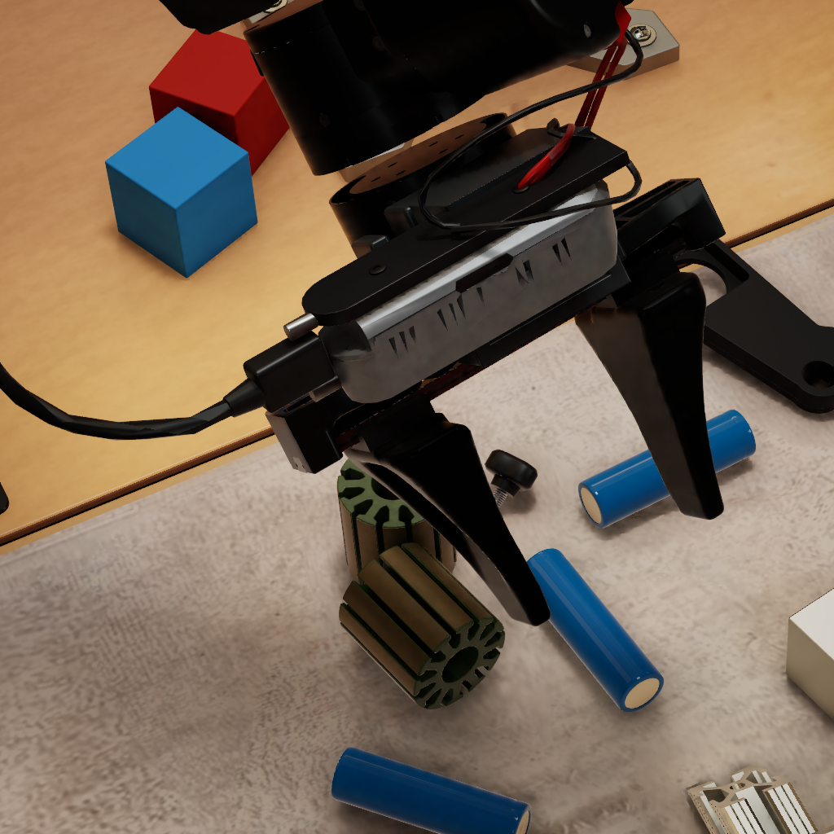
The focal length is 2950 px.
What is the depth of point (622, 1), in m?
0.805
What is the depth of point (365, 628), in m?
1.004
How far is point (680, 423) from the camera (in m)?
0.861
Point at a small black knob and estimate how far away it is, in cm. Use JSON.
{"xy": [504, 463], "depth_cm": 105.9}
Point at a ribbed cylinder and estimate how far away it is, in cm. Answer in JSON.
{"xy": [443, 616], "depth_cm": 99.0}
